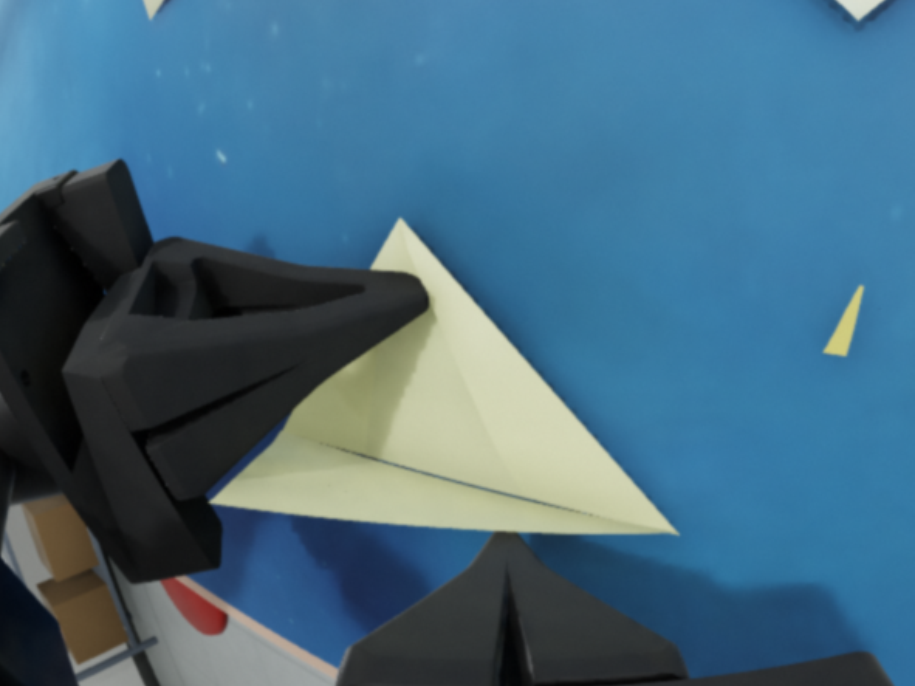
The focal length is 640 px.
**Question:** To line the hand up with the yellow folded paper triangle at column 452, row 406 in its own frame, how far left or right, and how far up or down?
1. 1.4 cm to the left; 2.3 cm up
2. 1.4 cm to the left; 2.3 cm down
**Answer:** 1.

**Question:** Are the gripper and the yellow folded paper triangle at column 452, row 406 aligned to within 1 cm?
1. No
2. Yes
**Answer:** 1.

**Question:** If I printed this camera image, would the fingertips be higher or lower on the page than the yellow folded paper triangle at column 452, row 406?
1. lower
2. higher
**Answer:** 1.

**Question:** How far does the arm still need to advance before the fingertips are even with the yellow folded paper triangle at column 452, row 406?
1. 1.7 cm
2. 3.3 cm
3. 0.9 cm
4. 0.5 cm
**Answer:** 2.

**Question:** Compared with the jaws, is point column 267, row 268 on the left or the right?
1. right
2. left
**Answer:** 2.

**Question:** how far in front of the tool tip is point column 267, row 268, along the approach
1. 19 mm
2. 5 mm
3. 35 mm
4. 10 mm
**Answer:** 3.

